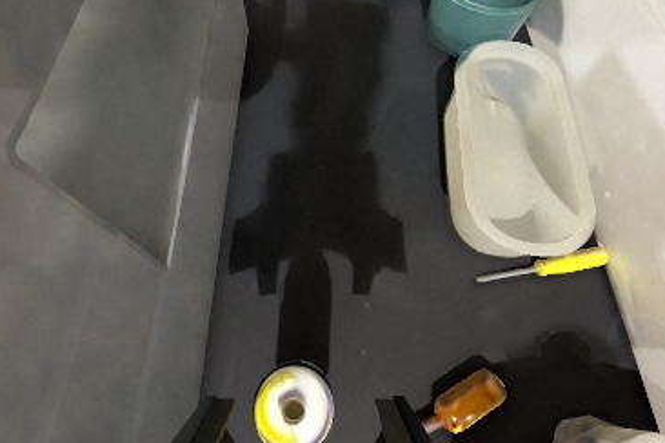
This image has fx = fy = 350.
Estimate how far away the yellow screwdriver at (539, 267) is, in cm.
26.8
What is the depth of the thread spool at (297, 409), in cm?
13.9
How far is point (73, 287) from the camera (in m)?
0.12
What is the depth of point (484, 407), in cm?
22.4
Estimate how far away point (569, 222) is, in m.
0.26
